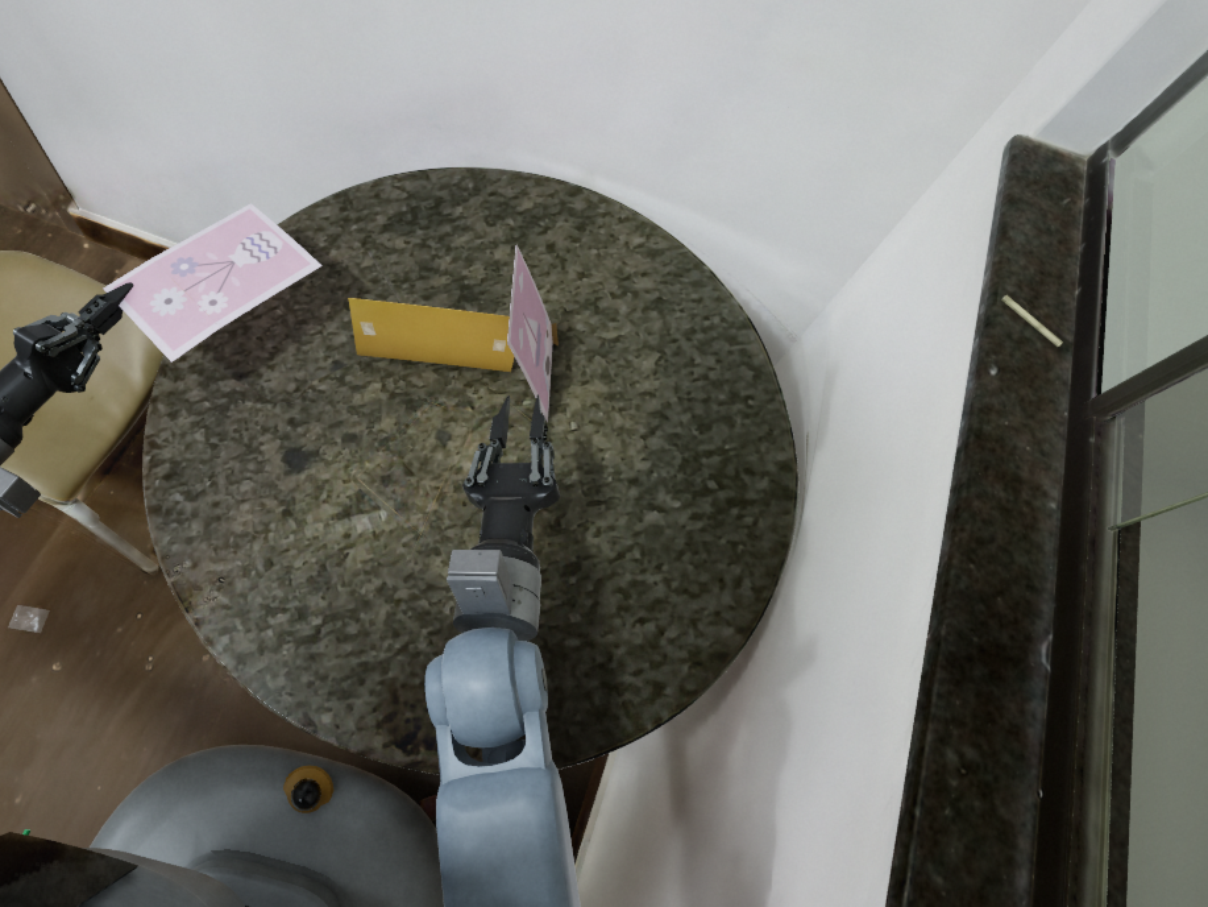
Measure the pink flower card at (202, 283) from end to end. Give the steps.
Physical size ≈ 18.7 cm
Edges: (137, 325), (284, 231)
Size in the image = √((284 - 137)² + (325 - 231)²) = 174 px
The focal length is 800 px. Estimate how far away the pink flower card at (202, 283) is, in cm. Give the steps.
Distance from the camera = focal length · physical size / size in the image = 800 · 18.7 / 174 = 86.0 cm
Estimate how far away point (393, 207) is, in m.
1.065
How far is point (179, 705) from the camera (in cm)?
145.8
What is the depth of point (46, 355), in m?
0.772
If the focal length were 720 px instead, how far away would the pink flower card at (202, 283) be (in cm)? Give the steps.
Distance from the camera = focal length · physical size / size in the image = 720 · 18.7 / 174 = 77.4 cm
